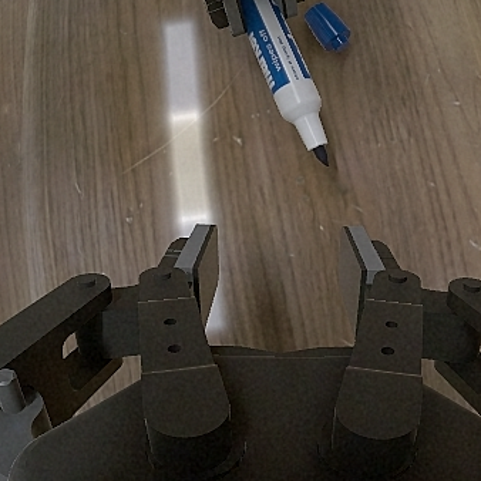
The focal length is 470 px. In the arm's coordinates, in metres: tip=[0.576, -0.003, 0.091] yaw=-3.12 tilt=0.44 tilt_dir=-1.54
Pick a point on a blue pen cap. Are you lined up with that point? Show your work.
Blue pen cap: pixel (330, 26)
Spot straight below the gripper: (277, 259)
Offset right in the image ≈ 0.027 m
Offset up in the image ≈ 0.126 m
Image right, in the arm's axes = (cos(yaw), sin(yaw)) = (cos(-3.12), sin(-3.12)) = (-1.000, -0.022)
Image up, in the arm's axes = (-sin(yaw), cos(yaw)) = (0.022, -1.000)
Move = offset right * image right + offset up * image up = 0.027 * (-1.000, -0.022) + 0.126 * (0.022, -1.000) = (-0.024, -0.127) m
Target = tip + move = (0.576, -0.003) + (-0.024, -0.127) = (0.552, -0.130) m
Length of the move = sqrt((-0.024)^2 + (-0.127)^2) = 0.129 m
Lined up (within 0.02 m)? 0.129 >= 0.02, so no
